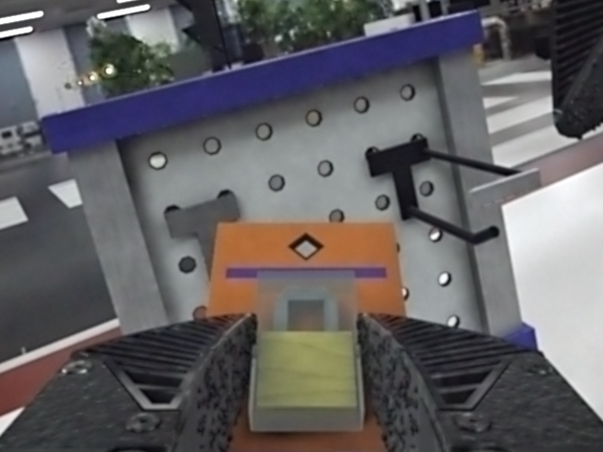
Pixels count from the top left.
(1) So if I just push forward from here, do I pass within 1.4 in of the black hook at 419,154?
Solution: Nope.
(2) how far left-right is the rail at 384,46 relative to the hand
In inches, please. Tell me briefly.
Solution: I'd say 1.4 in to the right.
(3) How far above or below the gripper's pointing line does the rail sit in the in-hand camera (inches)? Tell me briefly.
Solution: The rail is 3.4 in up.
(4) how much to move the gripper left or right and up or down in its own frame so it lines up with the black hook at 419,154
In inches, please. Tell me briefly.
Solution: Go 2.2 in to the right and 1.4 in up.
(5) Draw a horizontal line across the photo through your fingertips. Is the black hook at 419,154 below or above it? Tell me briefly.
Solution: In the photo, the black hook at 419,154 is above the fingertips.
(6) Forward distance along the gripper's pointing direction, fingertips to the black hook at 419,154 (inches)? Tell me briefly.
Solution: 6.5 in forward.
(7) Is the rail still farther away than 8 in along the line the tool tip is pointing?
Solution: Nope.
